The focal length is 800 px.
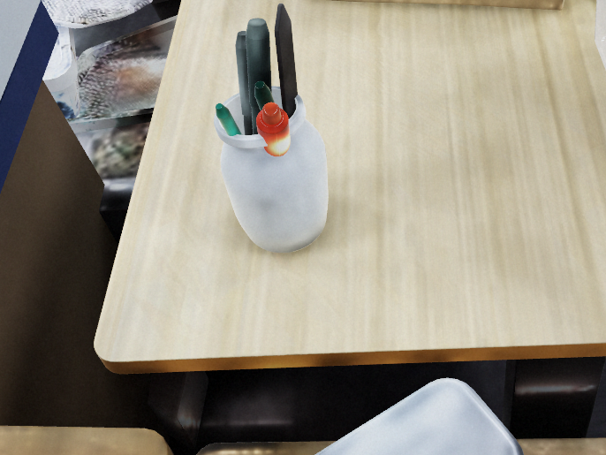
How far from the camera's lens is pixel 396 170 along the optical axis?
0.597m

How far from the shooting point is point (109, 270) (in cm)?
127.5

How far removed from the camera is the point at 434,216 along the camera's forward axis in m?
0.562

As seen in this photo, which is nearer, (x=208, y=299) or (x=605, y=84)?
(x=208, y=299)

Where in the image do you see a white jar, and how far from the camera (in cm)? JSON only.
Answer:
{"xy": [284, 223], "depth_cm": 53.2}

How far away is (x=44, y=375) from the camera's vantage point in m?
1.025

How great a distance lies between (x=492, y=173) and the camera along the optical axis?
580 millimetres

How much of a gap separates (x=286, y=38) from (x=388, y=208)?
0.503 feet

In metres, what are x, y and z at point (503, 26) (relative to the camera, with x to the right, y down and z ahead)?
(0.172, -0.173, 0.687)

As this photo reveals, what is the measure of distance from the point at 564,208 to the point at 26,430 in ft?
1.431

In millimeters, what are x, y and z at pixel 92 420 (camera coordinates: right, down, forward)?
(-300, 275, 1145)

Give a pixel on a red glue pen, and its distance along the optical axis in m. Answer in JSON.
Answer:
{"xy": [271, 135], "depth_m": 0.481}

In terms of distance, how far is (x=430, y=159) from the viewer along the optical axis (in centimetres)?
59.8

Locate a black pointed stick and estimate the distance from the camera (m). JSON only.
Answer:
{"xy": [289, 76], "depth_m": 0.494}

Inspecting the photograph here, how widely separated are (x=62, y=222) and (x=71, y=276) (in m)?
0.077

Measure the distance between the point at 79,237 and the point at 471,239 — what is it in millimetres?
773

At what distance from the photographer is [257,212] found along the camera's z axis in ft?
1.729

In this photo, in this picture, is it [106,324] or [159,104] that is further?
[159,104]

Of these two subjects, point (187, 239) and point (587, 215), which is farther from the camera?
point (187, 239)

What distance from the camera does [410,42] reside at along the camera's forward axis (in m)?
0.692
